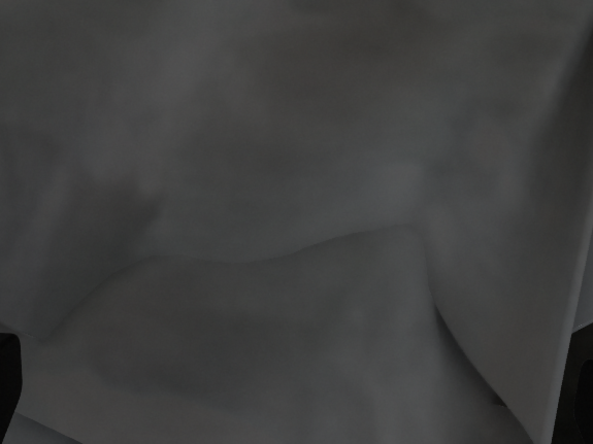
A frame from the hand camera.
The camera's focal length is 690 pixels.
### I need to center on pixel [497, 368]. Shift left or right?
right

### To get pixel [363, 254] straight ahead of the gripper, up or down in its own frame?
down

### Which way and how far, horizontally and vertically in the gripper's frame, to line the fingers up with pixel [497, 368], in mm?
right by 60 millimetres; down by 43 millimetres

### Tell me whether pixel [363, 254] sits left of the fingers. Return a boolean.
false

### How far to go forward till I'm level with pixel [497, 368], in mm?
80 millimetres

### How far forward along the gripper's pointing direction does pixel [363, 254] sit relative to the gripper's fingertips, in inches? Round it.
4 inches

